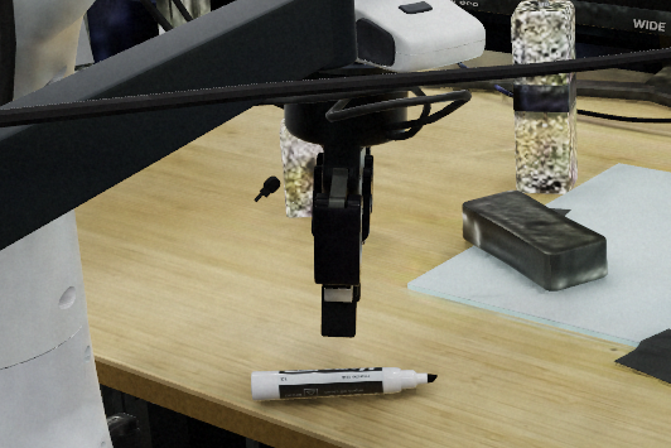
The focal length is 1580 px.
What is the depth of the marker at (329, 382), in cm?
97.9
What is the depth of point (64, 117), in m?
0.34
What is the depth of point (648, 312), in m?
1.07
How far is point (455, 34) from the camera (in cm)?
88.5
